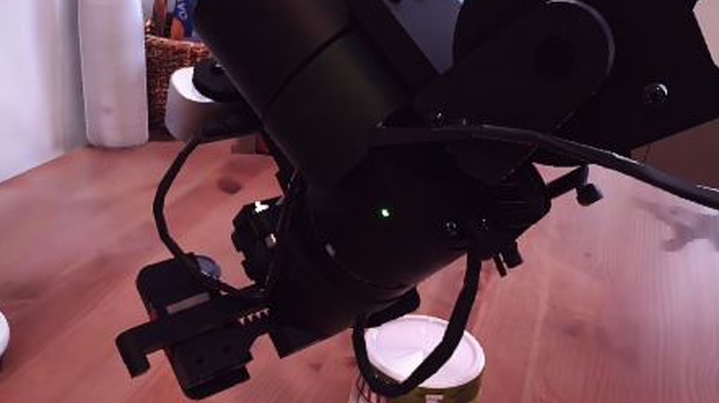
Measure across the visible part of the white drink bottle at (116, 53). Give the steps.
Real span ≈ 6.7 cm
Edges: (81, 55), (144, 52)
Span in the image = √((144 − 81)² + (55 − 52)²) = 63 px
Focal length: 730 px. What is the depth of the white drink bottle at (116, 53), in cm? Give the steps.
Depth = focal length × real span / span in the image = 730 × 6.7 / 63 = 77.6 cm
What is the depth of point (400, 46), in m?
0.205
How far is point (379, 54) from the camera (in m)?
0.218
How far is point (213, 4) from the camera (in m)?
0.223
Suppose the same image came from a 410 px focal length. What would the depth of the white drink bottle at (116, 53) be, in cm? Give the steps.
Depth = focal length × real span / span in the image = 410 × 6.7 / 63 = 43.6 cm
